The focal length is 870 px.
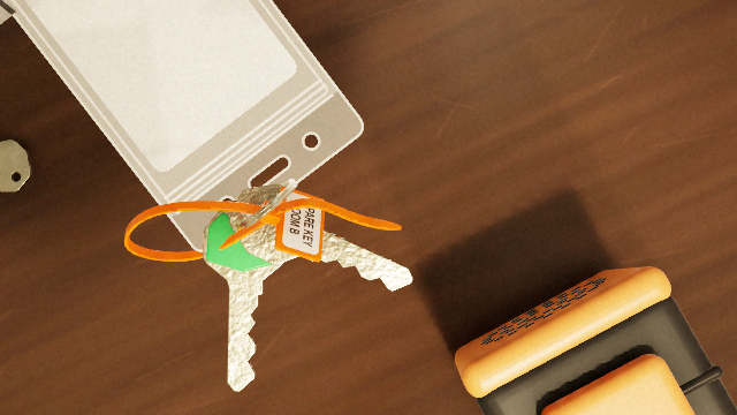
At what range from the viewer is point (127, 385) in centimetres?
38.9

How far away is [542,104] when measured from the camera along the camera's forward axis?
0.388 meters

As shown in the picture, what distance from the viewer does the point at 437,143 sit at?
15.33 inches

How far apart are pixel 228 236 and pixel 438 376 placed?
0.526ft

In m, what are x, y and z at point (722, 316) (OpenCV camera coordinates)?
(0.152, 0.047, 0.375)

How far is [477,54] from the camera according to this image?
0.392 metres

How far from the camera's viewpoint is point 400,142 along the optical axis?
39.1cm

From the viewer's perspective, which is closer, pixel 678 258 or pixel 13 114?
pixel 678 258

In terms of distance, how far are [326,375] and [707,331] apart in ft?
0.543

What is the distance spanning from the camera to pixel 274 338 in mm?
386

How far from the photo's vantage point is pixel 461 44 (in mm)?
393

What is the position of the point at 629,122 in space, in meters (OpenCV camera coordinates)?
(0.115, -0.037, 0.385)

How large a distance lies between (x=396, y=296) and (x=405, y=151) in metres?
0.065

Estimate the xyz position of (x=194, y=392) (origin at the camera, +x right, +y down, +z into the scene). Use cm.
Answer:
(-7.7, 8.2, 38.7)

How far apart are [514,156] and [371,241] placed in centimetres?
7.4

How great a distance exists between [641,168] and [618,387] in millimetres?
128

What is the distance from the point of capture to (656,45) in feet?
1.270

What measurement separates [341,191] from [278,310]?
0.196ft

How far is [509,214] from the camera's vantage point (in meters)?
0.385
